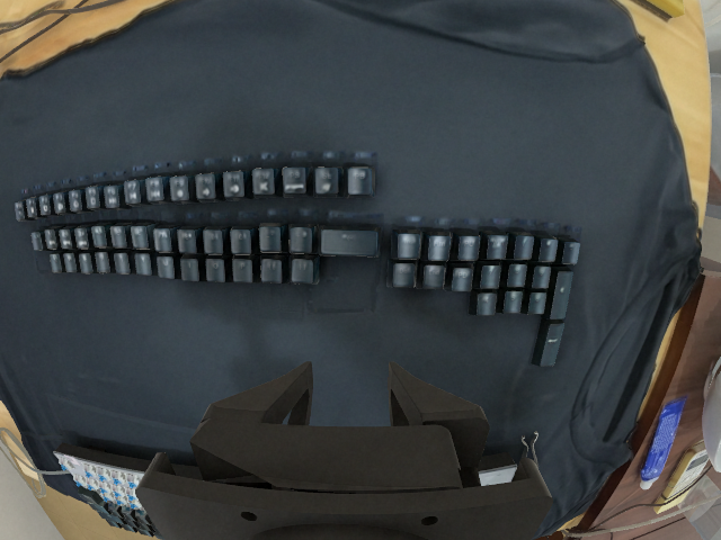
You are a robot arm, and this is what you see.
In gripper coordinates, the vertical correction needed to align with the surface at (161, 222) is 64 millimeters up.
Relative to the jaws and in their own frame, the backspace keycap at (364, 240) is 7 millimeters to the right, 53 millimeters up and 53 millimeters forward.
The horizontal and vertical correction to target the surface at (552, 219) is 130 millimeters to the right and 65 millimeters up.
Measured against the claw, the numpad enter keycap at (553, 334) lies right.
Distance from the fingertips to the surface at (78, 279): 224 millimeters.
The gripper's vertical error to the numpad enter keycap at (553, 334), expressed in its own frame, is 12 millimeters down.
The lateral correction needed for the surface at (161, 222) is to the left.
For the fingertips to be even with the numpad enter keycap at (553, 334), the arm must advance 52 millimeters.
